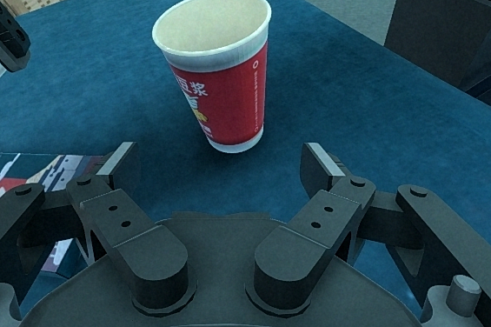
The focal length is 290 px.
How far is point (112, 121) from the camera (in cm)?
31.1
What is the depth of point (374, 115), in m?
0.253
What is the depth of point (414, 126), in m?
0.237
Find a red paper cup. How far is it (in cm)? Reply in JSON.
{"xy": [234, 50], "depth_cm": 16.5}
